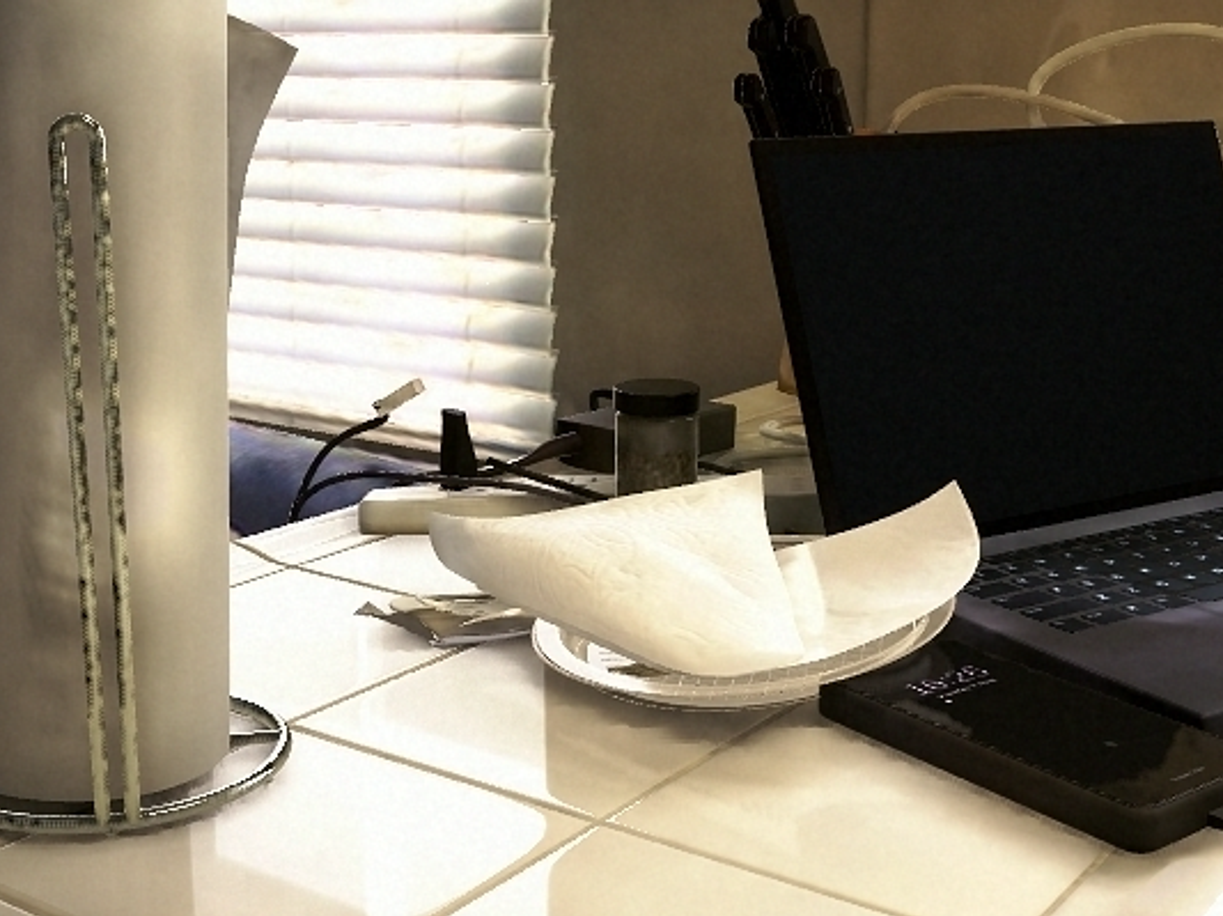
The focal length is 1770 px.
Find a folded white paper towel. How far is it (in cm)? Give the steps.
Pixel: (648, 600)
Edge pixels: (505, 602), (979, 544)
Span in the image = √((979 - 505)² + (602 - 544)²) = 478 px
True span ≈ 20.5 cm
Distance = focal length · true span / span in the image = 1770 · 20.5 / 478 = 75.9 cm
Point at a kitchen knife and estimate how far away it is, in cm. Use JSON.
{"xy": [749, 97], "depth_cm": 122.2}
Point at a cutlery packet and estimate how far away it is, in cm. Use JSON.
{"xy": [443, 630], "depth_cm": 78.4}
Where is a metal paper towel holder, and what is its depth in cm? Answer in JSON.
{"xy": [226, 795], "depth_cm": 61.9}
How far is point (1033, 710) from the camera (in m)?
0.677
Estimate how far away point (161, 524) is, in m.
0.600
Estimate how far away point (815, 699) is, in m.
0.733
